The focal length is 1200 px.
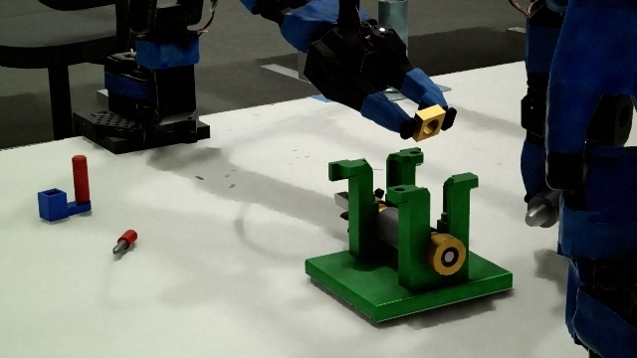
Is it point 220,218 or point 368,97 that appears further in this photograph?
point 220,218

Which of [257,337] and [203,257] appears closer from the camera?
[257,337]

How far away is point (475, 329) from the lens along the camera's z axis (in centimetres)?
74.9

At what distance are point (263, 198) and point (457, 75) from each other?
0.497 metres

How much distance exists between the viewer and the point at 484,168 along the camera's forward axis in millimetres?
1071

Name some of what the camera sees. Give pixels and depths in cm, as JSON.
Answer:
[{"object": "bushing", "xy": [437, 241], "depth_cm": 76.3}, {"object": "block", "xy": [435, 116], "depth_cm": 87.3}, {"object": "bolt", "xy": [128, 241], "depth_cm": 88.9}, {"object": "crank", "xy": [53, 212], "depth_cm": 95.4}]

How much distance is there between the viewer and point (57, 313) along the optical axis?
78.4 cm

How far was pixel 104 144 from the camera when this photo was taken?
1156 mm

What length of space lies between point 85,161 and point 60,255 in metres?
0.107

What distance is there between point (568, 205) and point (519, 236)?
0.278 m

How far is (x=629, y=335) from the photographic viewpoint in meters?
0.584

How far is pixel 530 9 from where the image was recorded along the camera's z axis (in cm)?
79.6

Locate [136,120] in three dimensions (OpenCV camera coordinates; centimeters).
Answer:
(-17.5, -5.6, 116.2)

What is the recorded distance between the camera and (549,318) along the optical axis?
30.01 inches

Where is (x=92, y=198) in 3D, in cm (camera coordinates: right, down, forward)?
(-19.0, 1.6, 101.1)

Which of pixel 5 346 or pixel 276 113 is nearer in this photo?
pixel 5 346

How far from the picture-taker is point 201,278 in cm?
83.7

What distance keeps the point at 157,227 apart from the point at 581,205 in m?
0.405
